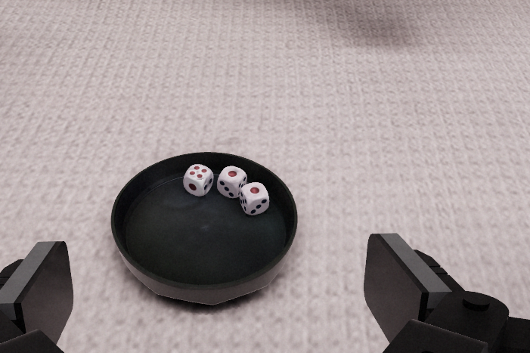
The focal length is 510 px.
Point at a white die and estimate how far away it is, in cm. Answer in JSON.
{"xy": [199, 178], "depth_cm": 24.0}
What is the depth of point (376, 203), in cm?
25.6
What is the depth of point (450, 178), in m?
0.268
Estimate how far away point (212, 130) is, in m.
0.294
